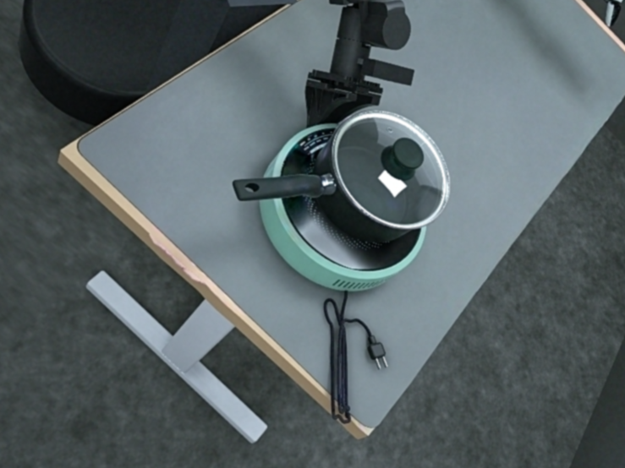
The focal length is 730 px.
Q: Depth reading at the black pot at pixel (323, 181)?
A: About 1037 mm.
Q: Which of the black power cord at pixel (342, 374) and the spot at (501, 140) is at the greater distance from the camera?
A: The spot at (501, 140).
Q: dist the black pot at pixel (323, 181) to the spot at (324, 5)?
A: About 501 mm.
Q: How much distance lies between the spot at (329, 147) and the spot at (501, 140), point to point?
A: About 524 mm.
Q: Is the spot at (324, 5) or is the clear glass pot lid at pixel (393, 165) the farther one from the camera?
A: The spot at (324, 5).
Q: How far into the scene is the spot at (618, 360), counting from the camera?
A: About 2351 mm.
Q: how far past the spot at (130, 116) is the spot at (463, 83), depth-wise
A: About 332 mm.
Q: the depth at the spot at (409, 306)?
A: About 1192 mm.
